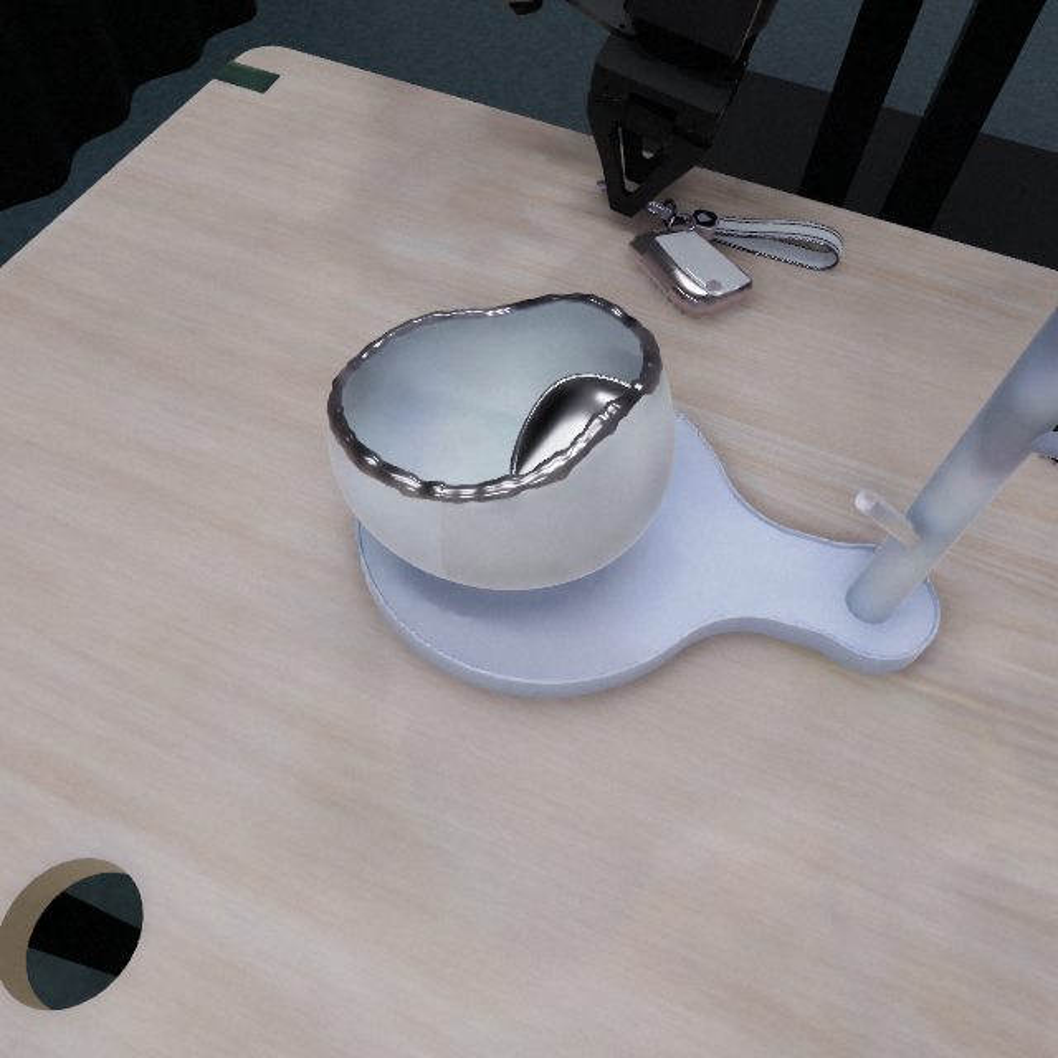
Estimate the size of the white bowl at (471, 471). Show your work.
True size ~ 12.3 cm
Edge pixels: (334, 472), (674, 422)
Apparent size = sqrt((674 - 334)**2 + (472 - 422)**2) = 344 px
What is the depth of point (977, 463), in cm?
28.5
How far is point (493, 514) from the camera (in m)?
0.295
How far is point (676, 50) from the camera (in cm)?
42.1
